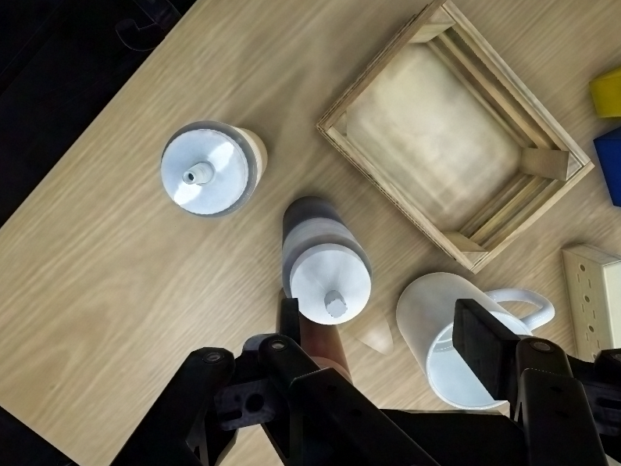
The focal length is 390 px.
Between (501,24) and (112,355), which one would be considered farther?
(112,355)

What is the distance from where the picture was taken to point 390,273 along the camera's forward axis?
0.36m

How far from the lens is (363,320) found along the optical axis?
0.37 meters

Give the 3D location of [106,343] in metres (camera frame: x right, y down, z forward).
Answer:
(-0.196, 0.106, 0.356)

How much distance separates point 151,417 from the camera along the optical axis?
0.08m

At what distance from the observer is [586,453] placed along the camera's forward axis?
0.07 meters

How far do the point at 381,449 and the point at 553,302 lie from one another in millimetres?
371

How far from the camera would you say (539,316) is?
29.4cm

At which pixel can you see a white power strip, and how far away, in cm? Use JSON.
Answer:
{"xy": [603, 312], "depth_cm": 33.3}

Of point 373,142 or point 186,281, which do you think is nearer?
point 373,142

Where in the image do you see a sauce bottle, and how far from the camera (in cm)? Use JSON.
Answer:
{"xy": [307, 231], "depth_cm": 21.8}

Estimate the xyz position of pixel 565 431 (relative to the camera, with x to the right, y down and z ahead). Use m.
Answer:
(0.048, 0.038, 0.078)

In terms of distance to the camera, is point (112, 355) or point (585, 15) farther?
point (112, 355)

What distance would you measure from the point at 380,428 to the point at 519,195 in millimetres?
291

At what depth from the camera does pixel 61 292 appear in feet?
1.12

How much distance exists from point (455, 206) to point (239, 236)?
0.19 meters

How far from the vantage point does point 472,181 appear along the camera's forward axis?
0.34 metres

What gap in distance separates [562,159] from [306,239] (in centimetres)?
20.6

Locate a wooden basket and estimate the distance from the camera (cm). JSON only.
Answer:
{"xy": [481, 136], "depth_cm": 33.1}

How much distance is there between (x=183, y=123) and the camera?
31.5 cm
